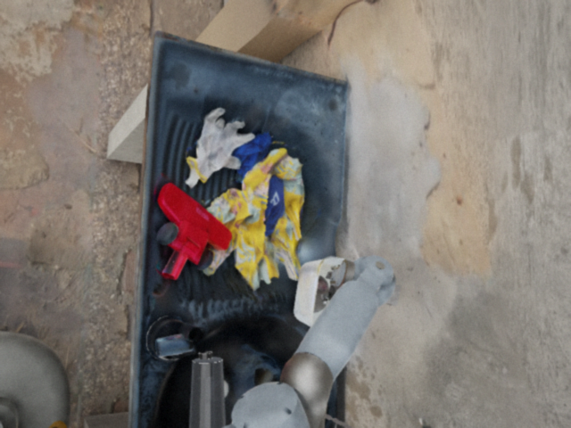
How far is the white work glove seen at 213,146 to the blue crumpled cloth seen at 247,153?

Approximately 100 mm.

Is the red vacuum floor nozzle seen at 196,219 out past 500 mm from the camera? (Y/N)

Y.

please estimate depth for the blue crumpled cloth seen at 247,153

Approximately 1178 mm.

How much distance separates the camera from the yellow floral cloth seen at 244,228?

Approximately 1183 mm.

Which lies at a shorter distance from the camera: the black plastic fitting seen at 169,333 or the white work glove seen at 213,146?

The black plastic fitting.

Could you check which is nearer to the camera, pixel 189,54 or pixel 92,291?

Pixel 189,54.

